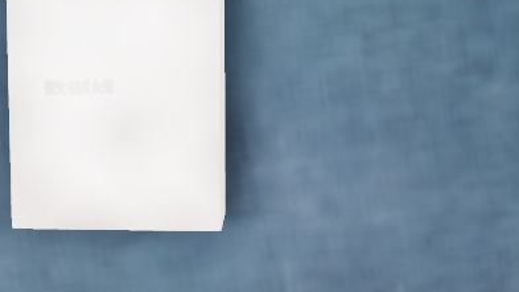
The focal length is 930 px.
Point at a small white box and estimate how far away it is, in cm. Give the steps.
Pixel: (74, 136)
Endpoints: (7, 85), (224, 85)
Size in the image = 224 - 7 = 217 px
True size: about 5.5 cm
Depth = focal length * true size / size in the image = 930 * 5.5 / 217 = 23.6 cm
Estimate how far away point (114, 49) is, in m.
0.239
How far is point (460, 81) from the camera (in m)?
0.267
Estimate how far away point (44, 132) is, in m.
0.241
